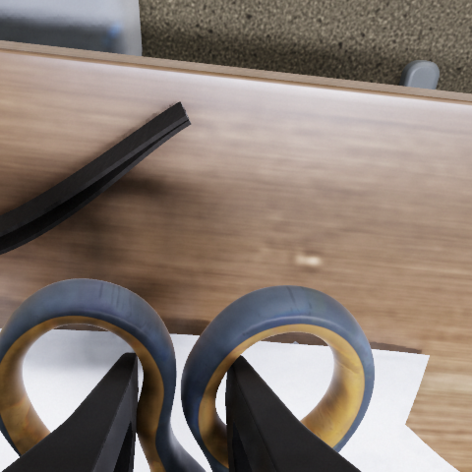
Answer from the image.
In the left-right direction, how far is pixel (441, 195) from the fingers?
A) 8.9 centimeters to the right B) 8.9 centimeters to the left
A) 8.9 centimeters to the right
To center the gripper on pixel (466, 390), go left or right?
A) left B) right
B) right
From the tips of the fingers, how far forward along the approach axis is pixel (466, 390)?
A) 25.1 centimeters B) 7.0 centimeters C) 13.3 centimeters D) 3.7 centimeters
B) 7.0 centimeters
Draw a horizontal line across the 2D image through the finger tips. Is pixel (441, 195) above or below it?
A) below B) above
B) above
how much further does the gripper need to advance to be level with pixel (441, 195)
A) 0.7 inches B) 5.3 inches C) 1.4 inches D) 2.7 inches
D) 2.7 inches
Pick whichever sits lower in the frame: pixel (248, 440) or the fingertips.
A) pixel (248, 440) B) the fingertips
A) pixel (248, 440)
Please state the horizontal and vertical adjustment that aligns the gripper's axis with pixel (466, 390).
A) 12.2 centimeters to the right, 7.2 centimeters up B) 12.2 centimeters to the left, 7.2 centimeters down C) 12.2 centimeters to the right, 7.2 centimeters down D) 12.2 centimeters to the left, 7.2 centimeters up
C) 12.2 centimeters to the right, 7.2 centimeters down
